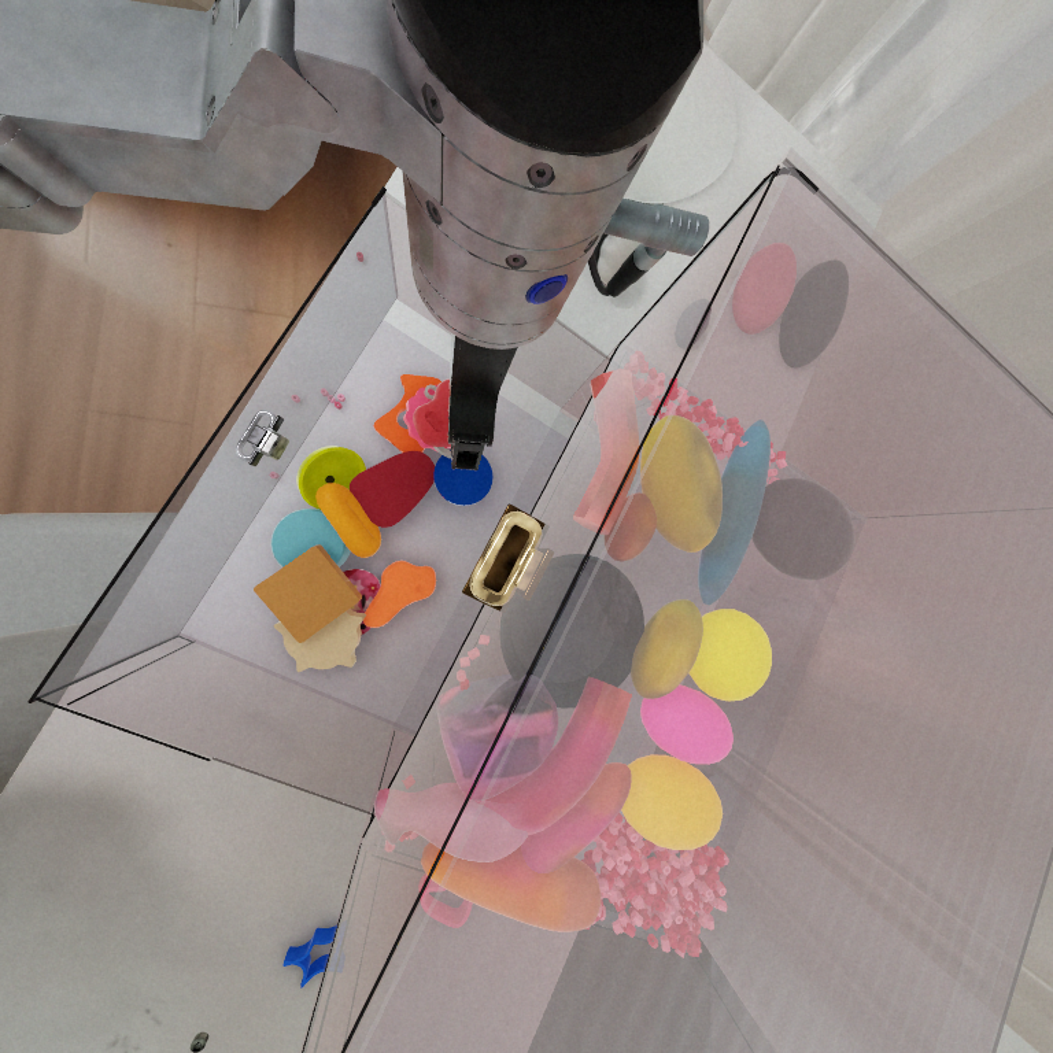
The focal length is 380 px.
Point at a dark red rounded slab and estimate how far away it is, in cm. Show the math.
Location: (379, 497)
Opposite edges: (363, 508), (431, 460)
Size in the image = sqrt((431 - 363)**2 + (508 - 460)**2) = 83 px
Real size ~ 6.7 cm
Depth = focal length * real size / size in the image = 380 * 6.7 / 83 = 30.7 cm
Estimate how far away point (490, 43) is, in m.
0.057
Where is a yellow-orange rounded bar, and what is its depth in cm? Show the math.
Location: (350, 516)
Opposite edges: (323, 485), (375, 553)
Size in the image = sqrt((375 - 323)**2 + (553 - 485)**2) = 86 px
Real size ~ 6.3 cm
Depth = focal length * real size / size in the image = 380 * 6.3 / 86 = 27.8 cm
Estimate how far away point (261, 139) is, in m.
0.080
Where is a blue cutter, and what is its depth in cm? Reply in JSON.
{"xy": [325, 935], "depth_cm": 30.6}
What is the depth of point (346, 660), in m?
0.296
